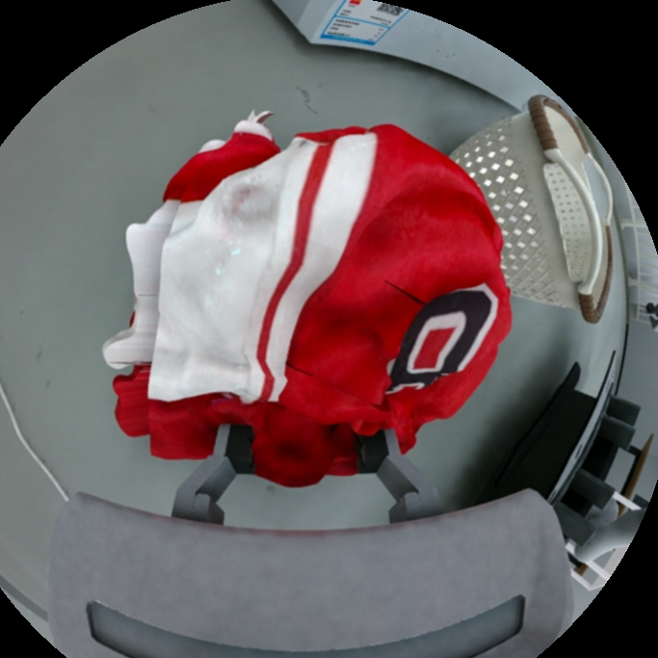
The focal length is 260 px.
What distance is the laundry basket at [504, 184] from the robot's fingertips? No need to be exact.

~25 centimeters

